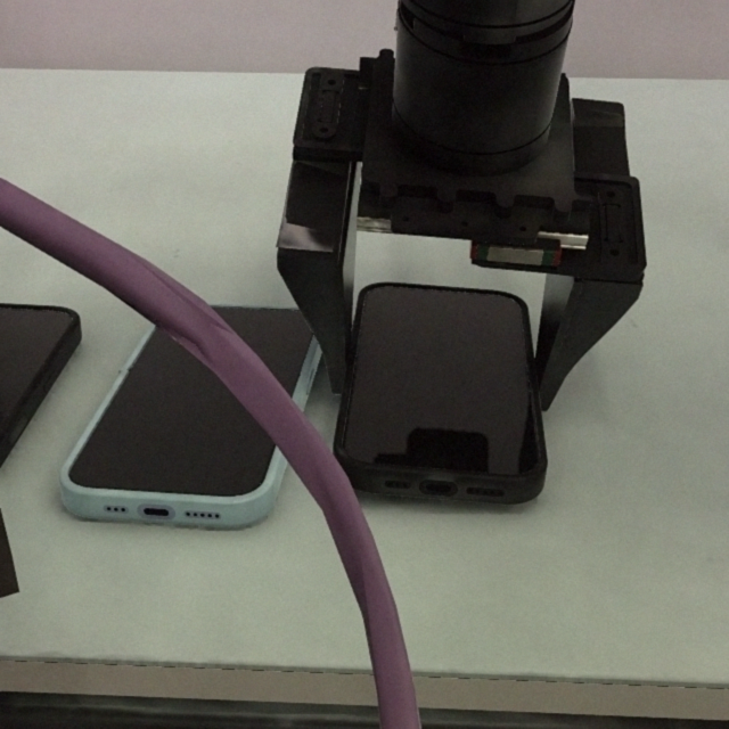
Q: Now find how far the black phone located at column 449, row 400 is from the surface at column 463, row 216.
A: 3.0 inches
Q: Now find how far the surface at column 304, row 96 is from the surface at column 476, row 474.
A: 6.5 inches
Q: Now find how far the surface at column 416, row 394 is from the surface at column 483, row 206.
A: 3.2 inches
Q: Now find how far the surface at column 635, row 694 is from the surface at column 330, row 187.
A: 8.2 inches
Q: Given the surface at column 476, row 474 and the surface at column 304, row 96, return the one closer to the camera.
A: the surface at column 476, row 474
